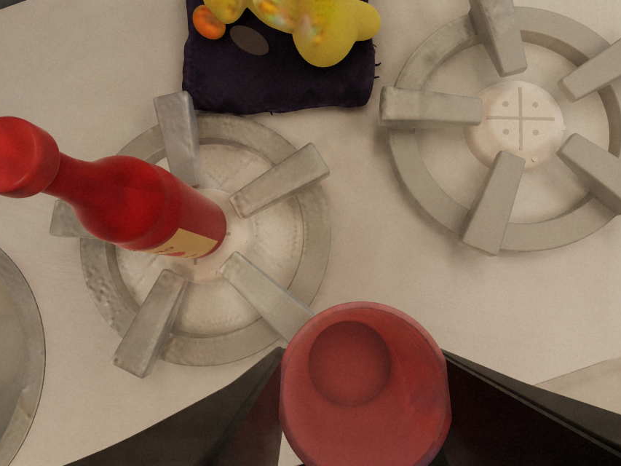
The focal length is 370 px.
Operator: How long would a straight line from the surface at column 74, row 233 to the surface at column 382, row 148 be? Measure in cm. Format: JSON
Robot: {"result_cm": 16.0}
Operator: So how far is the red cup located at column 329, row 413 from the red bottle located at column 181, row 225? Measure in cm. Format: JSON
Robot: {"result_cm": 8.2}
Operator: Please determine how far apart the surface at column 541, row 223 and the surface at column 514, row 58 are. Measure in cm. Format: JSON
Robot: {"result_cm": 8.1}
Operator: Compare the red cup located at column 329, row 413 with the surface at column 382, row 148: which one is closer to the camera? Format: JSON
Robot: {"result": "red cup located at column 329, row 413"}
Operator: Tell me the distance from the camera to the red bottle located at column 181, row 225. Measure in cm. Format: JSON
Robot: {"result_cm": 13.0}
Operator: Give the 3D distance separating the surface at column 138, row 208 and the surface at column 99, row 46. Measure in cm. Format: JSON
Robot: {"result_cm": 16.3}
